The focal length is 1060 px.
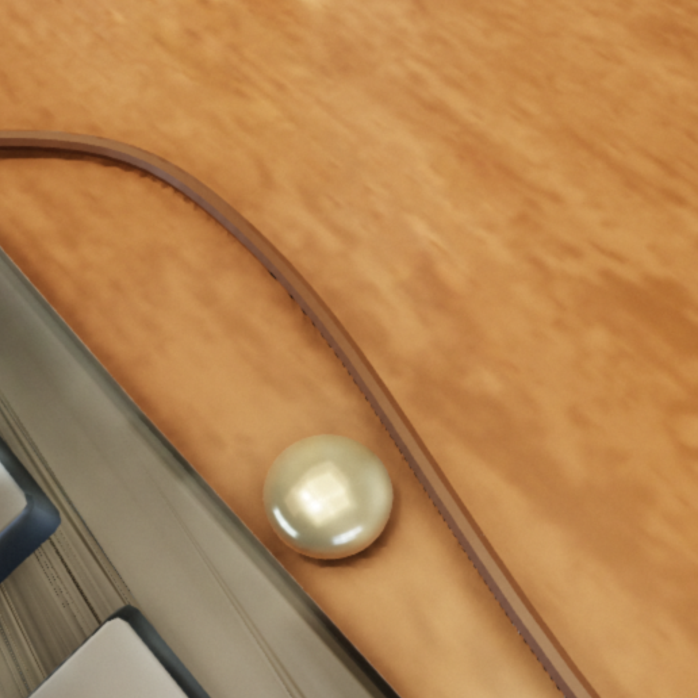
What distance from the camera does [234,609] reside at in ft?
0.348

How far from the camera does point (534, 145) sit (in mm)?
180

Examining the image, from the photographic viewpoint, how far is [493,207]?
6.79 inches

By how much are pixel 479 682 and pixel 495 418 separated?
0.123 ft

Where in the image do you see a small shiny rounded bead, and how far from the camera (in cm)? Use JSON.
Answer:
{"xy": [349, 501], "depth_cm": 13.5}

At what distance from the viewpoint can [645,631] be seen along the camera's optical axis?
0.441ft

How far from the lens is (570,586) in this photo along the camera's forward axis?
138mm

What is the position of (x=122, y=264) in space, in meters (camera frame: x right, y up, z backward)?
(-0.036, 0.013, -0.166)

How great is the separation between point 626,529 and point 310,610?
0.055 metres

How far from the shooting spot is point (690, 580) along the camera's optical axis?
0.453 feet

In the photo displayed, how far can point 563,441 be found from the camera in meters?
0.149

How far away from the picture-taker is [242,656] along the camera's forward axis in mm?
104

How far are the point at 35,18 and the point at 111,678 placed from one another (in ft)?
0.458

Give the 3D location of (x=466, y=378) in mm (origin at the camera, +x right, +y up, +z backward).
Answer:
(17, -4, -155)
